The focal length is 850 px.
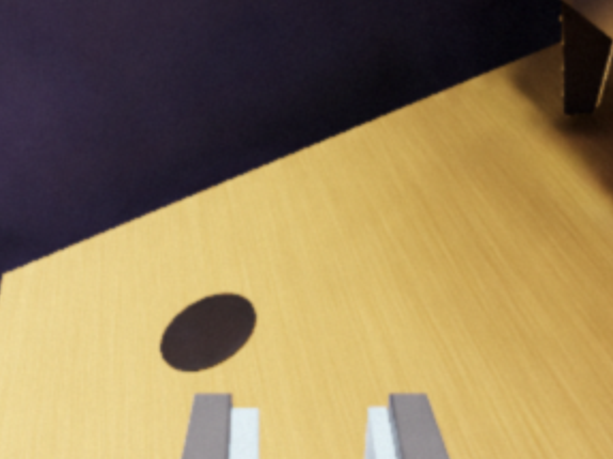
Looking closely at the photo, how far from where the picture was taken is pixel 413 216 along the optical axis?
502mm

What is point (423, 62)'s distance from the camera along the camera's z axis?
672 mm

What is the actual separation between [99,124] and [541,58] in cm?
31.8

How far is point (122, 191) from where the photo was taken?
25.72 inches

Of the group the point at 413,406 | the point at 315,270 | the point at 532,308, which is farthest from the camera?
the point at 315,270

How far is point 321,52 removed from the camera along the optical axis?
2.083 feet

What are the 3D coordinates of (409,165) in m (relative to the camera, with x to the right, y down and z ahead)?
(0.065, -0.041, 0.543)

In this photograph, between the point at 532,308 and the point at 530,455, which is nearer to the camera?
the point at 530,455

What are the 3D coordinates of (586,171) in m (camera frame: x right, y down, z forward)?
(0.155, -0.032, 0.480)

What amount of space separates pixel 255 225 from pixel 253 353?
0.116m

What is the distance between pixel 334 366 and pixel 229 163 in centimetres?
27.5

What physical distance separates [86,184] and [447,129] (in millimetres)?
276

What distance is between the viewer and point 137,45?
1.939ft

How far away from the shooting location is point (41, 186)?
2.103 feet

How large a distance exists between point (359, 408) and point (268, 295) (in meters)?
0.109

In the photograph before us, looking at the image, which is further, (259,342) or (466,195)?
(466,195)

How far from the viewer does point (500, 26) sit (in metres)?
0.669

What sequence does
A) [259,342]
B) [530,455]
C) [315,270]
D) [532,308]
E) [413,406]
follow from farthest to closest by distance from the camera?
[315,270], [259,342], [532,308], [530,455], [413,406]

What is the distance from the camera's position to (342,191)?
547mm

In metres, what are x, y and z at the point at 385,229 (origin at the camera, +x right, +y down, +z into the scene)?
(0.046, 0.000, 0.501)

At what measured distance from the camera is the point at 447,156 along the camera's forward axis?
53.6cm
